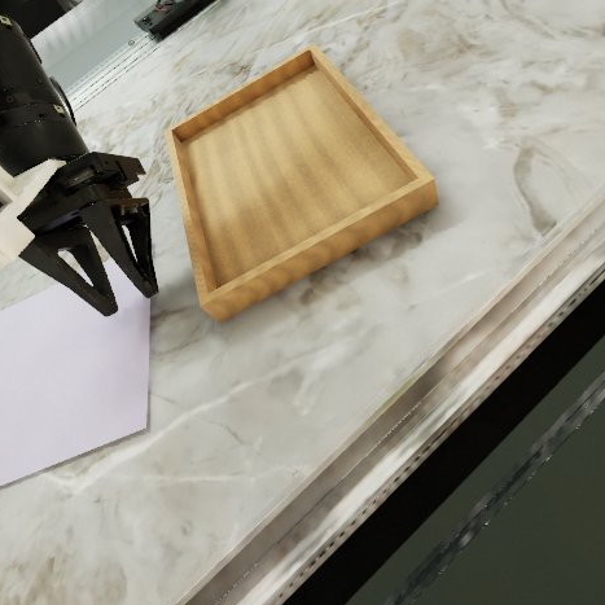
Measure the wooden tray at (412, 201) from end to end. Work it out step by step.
Real size: about 18.2 cm
Endpoints: (216, 306), (436, 186)
Size in pixels = sqrt((436 - 216)^2 + (306 - 186)^2) = 251 px
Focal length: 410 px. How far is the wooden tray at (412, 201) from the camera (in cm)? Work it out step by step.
Distance from the camera = focal length * real size / size in pixels = 410 * 18.2 / 251 = 29.7 cm
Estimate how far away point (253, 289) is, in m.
0.306
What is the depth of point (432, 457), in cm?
28.9
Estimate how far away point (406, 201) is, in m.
0.293
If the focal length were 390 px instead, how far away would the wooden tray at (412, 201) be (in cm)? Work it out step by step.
Distance from the camera = focal length * real size / size in pixels = 390 * 18.2 / 251 = 28.3 cm
